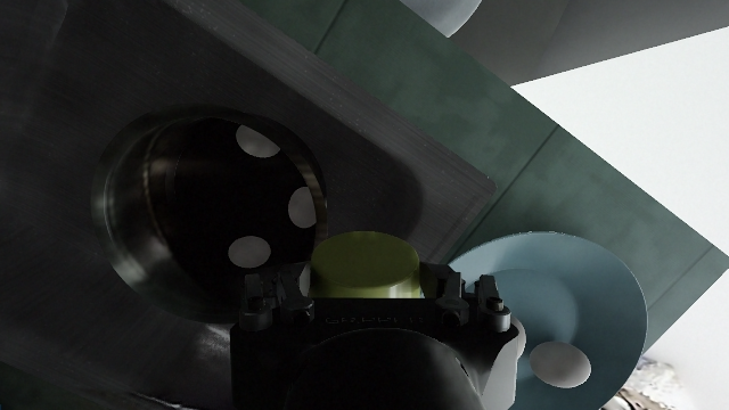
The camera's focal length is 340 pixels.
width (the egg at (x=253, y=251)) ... 5.1 cm
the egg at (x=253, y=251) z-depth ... 43.4 cm
